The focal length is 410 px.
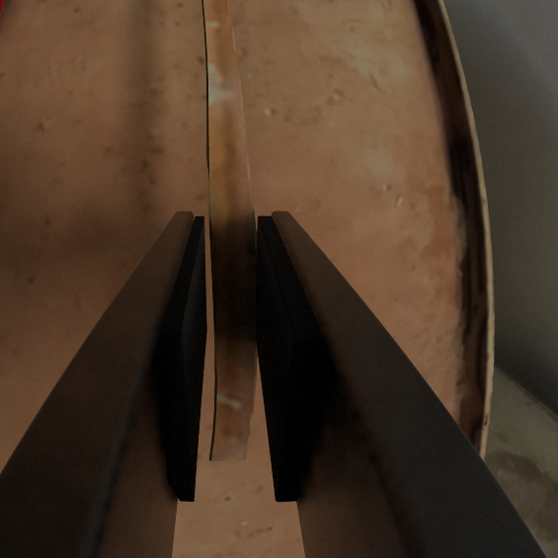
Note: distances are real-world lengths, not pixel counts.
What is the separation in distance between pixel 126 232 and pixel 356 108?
0.364 ft

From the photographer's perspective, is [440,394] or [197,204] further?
[440,394]

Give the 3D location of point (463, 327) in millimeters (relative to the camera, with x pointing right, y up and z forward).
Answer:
(94, -24, 194)

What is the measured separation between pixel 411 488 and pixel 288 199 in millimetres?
145

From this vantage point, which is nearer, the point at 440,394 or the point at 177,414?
the point at 177,414

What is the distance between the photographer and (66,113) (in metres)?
0.13

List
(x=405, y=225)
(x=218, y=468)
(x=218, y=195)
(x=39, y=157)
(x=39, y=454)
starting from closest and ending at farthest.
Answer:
1. (x=39, y=454)
2. (x=218, y=195)
3. (x=39, y=157)
4. (x=218, y=468)
5. (x=405, y=225)

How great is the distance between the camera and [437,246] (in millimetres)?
186

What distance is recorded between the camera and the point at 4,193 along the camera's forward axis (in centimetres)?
12.4

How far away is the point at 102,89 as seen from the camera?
13.5cm

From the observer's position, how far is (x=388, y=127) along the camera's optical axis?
0.576ft

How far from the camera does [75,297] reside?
135 mm

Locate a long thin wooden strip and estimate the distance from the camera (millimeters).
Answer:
(233,443), 94 millimeters

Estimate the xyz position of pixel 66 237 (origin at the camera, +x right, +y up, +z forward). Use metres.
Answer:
(-0.076, 0.015, 0.133)

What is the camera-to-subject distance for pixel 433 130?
184 millimetres

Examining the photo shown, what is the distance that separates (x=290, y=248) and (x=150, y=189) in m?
0.10

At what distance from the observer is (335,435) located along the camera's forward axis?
35mm

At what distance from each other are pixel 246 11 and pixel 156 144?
0.07m
